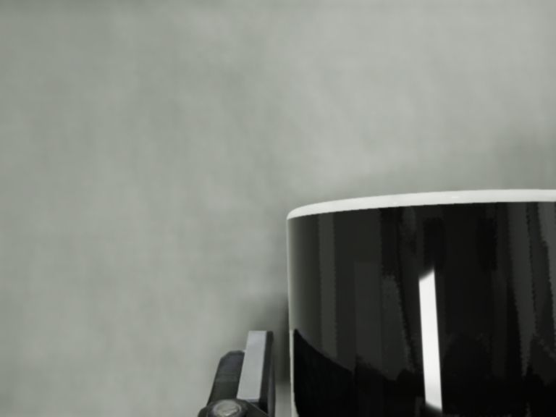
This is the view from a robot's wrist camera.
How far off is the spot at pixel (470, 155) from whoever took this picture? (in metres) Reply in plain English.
The camera is separated from the spot at pixel (470, 155) by 0.203 meters.

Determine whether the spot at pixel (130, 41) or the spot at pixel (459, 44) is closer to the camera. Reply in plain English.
Out of the spot at pixel (130, 41) and the spot at pixel (459, 44), closest to the camera is the spot at pixel (130, 41).

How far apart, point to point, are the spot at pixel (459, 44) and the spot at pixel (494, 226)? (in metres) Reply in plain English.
The actual distance between the spot at pixel (459, 44) and the spot at pixel (494, 226) is close to 0.117 meters.

